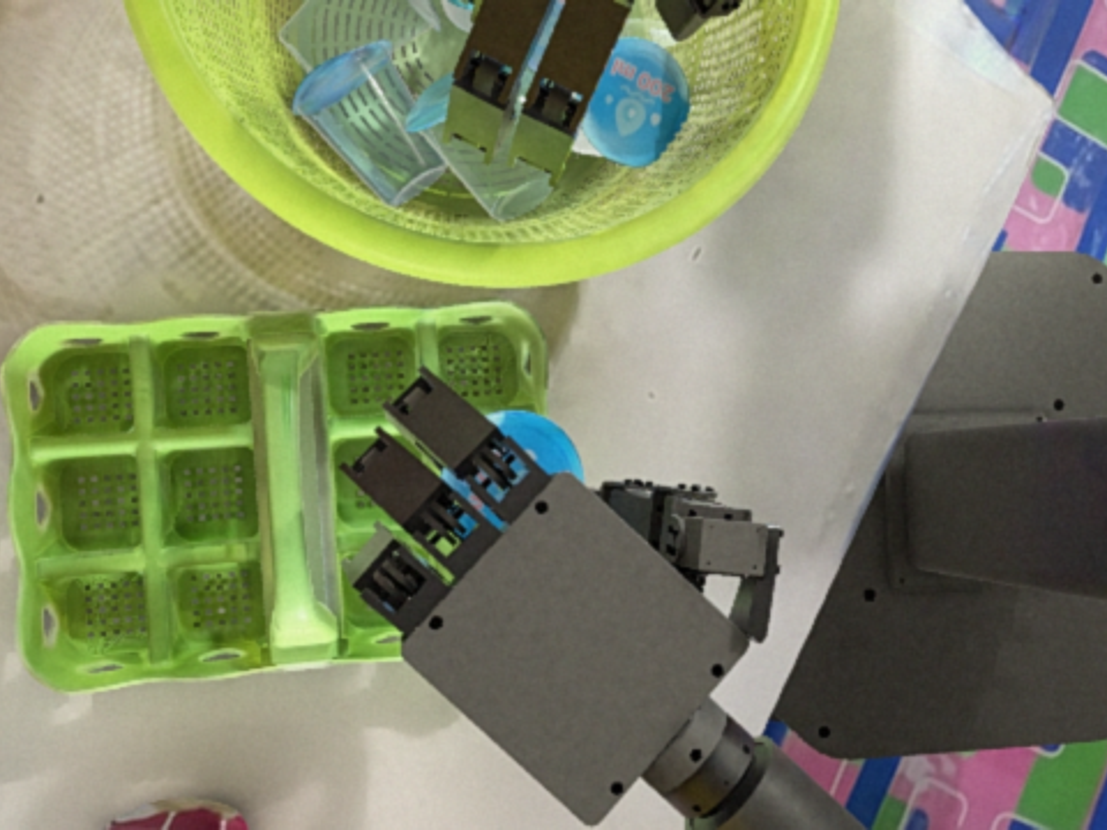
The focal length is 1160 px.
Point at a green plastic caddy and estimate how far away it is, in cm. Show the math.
Location: (54, 577)
Edges: (271, 311), (290, 670)
Size in the image = √((290 - 271)² + (670 - 311)²) = 360 px
True size ≈ 20.0 cm
Depth = focal length · true size / size in the image = 1160 · 20.0 / 360 = 64.4 cm
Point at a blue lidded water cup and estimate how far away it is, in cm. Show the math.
Location: (351, 116)
Edges: (332, 57), (400, 204)
Size in the image = √((400 - 332)² + (204 - 57)²) = 162 px
True size ≈ 9.1 cm
Depth = focal length · true size / size in the image = 1160 · 9.1 / 162 = 65.2 cm
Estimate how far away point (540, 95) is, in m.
0.490
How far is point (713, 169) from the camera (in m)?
0.580
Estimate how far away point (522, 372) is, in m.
0.713
